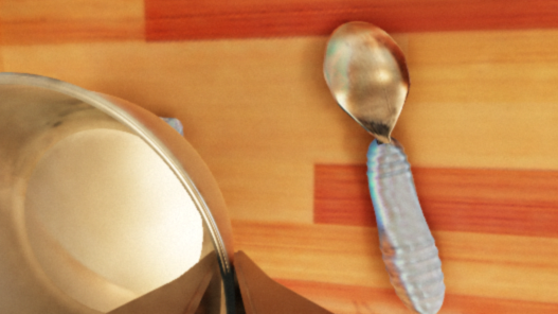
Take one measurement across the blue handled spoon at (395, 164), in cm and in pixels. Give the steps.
Actual size ≈ 12.6 cm
Edges: (350, 22), (441, 306)
Apparent size = √((441 - 350)² + (306 - 22)²) = 298 px
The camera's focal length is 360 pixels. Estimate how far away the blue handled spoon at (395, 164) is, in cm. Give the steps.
Distance = focal length · actual size / apparent size = 360 · 12.6 / 298 = 15.2 cm
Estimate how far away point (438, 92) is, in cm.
15.7
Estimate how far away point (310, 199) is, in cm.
17.2
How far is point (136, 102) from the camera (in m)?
0.183
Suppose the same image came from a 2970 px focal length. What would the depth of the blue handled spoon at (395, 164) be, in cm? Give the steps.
Distance = focal length · actual size / apparent size = 2970 · 12.6 / 298 = 125.6 cm
